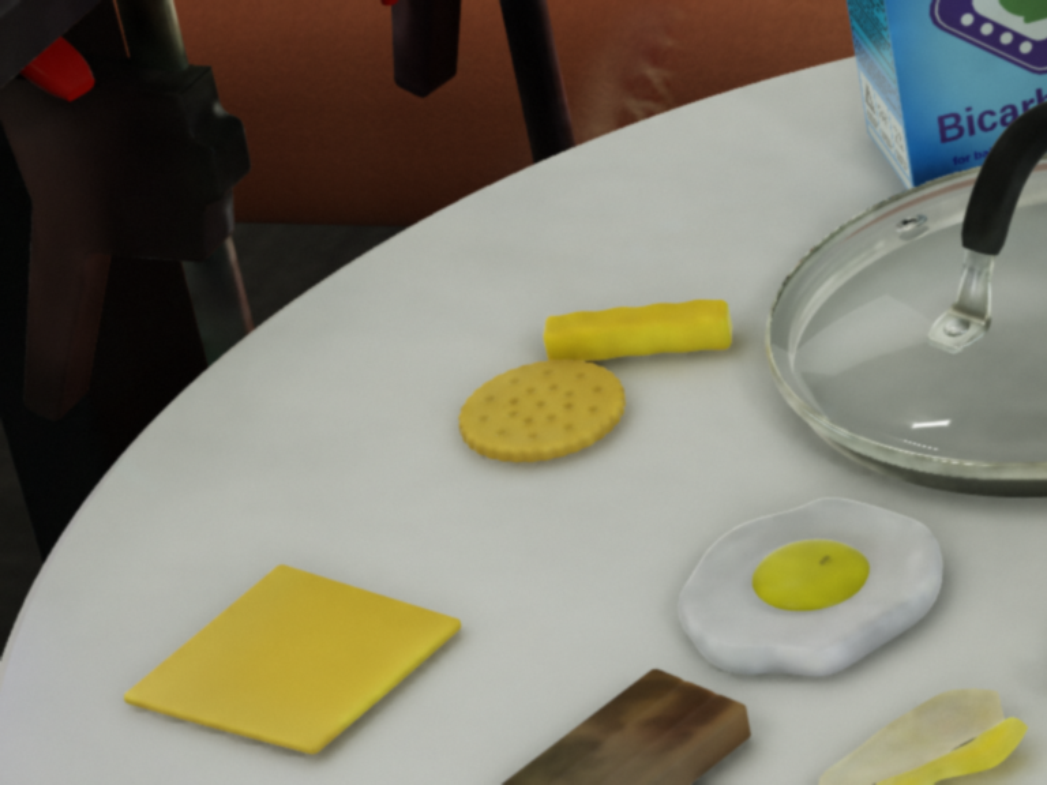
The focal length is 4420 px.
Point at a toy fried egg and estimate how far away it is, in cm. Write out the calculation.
Pixel: (885, 568)
Edges: (685, 630), (939, 550)
Size in the image = √((939 − 685)² + (630 − 550)²) = 266 px
Actual size ≈ 6.9 cm
Distance from the camera = focal length × actual size ÷ size in the image = 4420 × 6.9 ÷ 266 = 114.7 cm
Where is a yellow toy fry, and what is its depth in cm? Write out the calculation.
Pixel: (694, 329)
Edges: (544, 338), (731, 323)
Size in the image = √((731 − 544)² + (338 − 323)²) = 188 px
Actual size ≈ 5.4 cm
Distance from the camera = focal length × actual size ÷ size in the image = 4420 × 5.4 ÷ 188 = 127.0 cm
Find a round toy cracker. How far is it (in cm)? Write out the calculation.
Pixel: (533, 417)
Edges: (459, 431), (624, 390)
Size in the image = √((624 − 459)² + (431 − 390)²) = 170 px
Actual size ≈ 4.8 cm
Distance from the camera = focal length × actual size ÷ size in the image = 4420 × 4.8 ÷ 170 = 124.8 cm
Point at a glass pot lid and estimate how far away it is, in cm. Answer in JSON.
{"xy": [949, 329], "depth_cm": 119.6}
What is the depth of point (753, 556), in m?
1.154
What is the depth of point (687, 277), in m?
1.298
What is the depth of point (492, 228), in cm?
134.1
